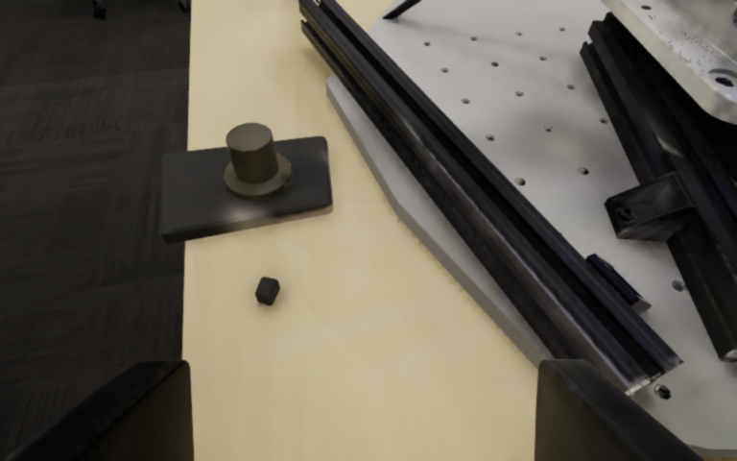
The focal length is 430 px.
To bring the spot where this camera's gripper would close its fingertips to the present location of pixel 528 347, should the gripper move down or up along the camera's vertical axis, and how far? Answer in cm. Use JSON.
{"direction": "down", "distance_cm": 2.0}

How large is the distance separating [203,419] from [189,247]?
90 mm

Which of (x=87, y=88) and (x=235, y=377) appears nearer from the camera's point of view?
(x=235, y=377)

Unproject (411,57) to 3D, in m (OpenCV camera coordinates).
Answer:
(0.033, -0.133, 0.327)

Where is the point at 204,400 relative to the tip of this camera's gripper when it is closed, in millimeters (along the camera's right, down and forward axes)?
(-66, 39, 98)

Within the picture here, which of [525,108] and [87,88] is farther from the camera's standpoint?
[87,88]

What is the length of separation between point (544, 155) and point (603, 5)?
23.8cm

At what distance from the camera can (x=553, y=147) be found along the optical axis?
262 millimetres

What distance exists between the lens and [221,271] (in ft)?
0.700

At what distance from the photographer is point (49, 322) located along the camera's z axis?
3.182ft

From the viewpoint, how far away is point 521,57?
0.330m

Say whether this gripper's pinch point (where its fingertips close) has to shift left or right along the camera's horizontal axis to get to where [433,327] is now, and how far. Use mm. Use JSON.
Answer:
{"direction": "right", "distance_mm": 31}

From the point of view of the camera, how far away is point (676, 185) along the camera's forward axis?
0.208 metres

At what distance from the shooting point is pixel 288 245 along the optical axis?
0.224 m

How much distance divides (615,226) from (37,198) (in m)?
1.458

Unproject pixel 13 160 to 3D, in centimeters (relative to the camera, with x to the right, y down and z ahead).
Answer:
(-108.5, -21.3, 130.1)

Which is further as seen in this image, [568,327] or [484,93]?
[484,93]

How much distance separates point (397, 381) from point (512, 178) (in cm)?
13.4

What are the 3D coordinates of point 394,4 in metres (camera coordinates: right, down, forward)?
(0.024, -0.205, 0.386)

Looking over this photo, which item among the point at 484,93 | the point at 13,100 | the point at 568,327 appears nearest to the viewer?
the point at 568,327

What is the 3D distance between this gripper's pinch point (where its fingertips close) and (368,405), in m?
0.106

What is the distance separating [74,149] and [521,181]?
1.509 m

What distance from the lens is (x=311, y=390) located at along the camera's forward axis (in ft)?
0.580

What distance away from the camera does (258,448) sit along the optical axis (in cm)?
16.3

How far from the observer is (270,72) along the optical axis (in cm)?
33.1

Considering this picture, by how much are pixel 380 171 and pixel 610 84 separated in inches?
7.04

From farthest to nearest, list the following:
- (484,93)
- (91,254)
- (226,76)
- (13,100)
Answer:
(13,100), (91,254), (226,76), (484,93)
